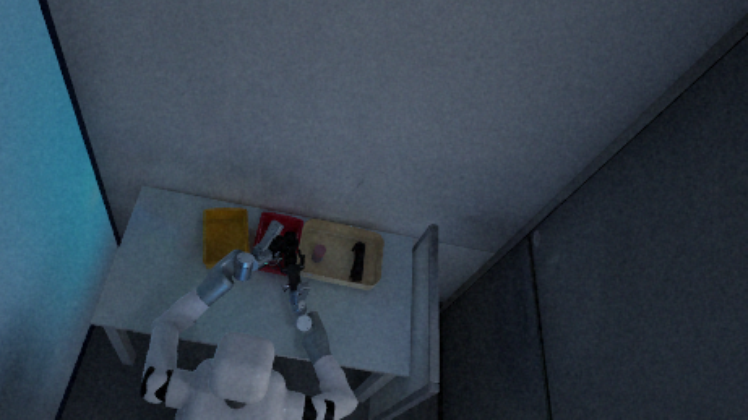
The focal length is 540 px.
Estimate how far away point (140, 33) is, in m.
1.582
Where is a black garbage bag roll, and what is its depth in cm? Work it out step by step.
Position in the image: (361, 250)
Edge pixels: (355, 280), (359, 241)
Size in pixels = sqrt((359 - 355)^2 + (280 - 241)^2) = 39 px
True size ≈ 17.1 cm
Depth = focal length * true size / size in pixels = 540 * 17.1 / 39 = 236.8 cm
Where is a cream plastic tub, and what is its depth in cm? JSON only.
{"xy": [343, 260], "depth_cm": 228.0}
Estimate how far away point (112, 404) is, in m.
2.473
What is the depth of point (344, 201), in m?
2.229
